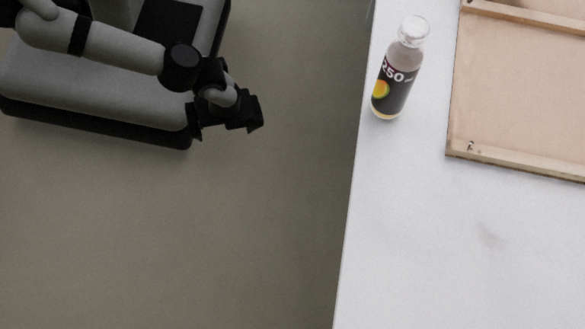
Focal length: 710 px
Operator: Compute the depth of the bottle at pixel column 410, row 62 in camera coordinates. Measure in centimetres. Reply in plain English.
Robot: Maybe 92.0 centimeters.
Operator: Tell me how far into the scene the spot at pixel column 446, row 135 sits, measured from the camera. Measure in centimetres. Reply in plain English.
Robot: 104.3 centimeters.
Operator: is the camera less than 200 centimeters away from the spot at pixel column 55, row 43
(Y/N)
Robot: Y.
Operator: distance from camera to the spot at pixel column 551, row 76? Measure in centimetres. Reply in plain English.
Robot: Around 110.5 centimeters.
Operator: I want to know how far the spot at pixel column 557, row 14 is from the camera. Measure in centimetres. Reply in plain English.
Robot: I'd estimate 116.6 centimeters.
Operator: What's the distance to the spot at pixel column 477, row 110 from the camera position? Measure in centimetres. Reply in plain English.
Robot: About 106.4 centimeters from the camera.
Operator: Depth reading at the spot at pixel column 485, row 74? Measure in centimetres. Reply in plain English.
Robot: The spot at pixel column 485, row 74 sits about 109.6 centimeters away.
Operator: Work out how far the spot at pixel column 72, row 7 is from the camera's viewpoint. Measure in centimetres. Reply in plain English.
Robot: Estimated at 164.9 centimeters.
